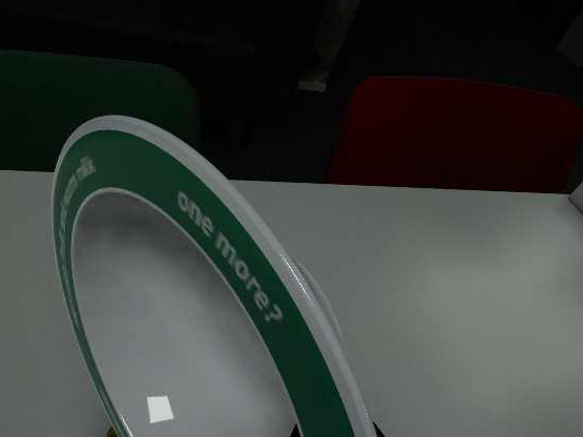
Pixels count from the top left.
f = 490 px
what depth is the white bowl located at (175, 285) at 20.1 centimeters
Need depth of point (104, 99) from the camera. 46.8 centimeters
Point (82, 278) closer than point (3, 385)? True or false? true
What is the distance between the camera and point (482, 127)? 76.5 centimeters
